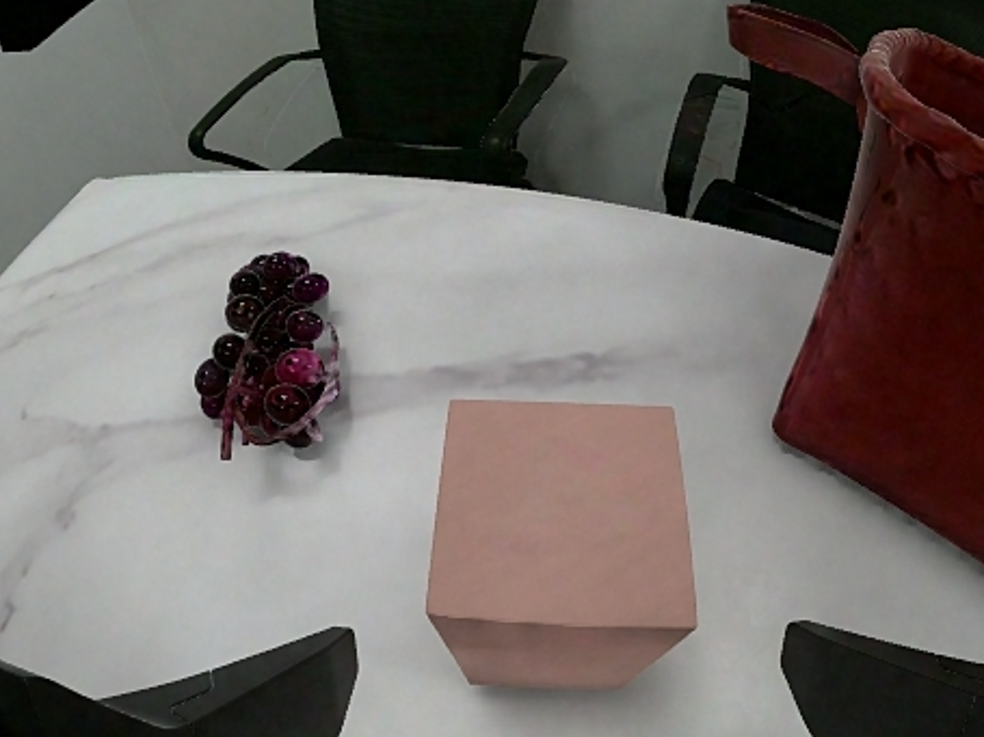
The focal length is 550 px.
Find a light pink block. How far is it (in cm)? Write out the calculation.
Position in the image: (528, 515)
Edges: (432, 541), (692, 550)
Size in the image = √((692 - 432)² + (550 - 541)²) = 260 px
Physical size ≈ 5.9 cm
Distance from the camera = focal length × physical size / size in the image = 550 × 5.9 / 260 = 12.5 cm
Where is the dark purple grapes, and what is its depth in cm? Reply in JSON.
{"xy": [282, 331], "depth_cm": 28.5}
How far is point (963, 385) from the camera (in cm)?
16.1
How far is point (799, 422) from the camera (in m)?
0.236
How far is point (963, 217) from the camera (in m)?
0.124
